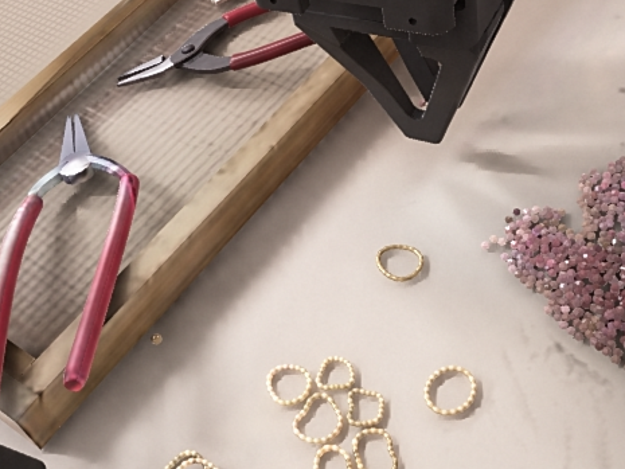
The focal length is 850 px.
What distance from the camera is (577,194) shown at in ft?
1.06

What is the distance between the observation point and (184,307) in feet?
1.05

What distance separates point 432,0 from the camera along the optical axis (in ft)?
0.74

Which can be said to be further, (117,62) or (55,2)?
(55,2)

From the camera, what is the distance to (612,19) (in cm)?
37.9

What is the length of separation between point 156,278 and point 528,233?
0.14 metres

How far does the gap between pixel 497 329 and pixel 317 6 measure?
12.3 centimetres

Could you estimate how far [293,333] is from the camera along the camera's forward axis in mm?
305

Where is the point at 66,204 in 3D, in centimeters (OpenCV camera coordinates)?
(-10.5, -1.2, 35.6)

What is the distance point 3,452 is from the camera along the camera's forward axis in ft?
0.53

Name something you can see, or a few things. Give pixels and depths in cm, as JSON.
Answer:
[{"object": "red handled pliers", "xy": [239, 61], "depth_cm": 37.4}]

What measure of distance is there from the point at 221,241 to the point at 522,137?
12.6 cm

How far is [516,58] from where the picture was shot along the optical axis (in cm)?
37.4

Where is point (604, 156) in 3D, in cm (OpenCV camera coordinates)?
(11.0, -3.0, 33.2)

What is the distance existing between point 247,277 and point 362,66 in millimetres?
90

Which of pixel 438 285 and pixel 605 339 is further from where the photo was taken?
pixel 438 285

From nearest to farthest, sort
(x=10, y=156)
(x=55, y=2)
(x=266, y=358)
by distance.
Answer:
1. (x=266, y=358)
2. (x=10, y=156)
3. (x=55, y=2)

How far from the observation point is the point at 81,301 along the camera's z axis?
1.056 feet
